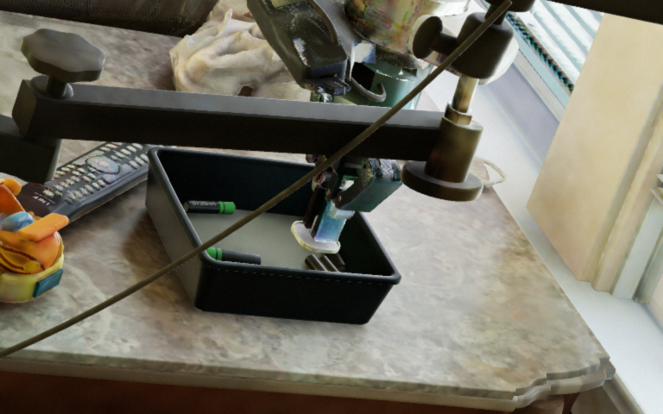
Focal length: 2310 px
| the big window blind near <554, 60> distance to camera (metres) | 2.28 |
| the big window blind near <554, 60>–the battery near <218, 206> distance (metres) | 0.53 |
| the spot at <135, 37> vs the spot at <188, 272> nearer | spot at <188, 272> |
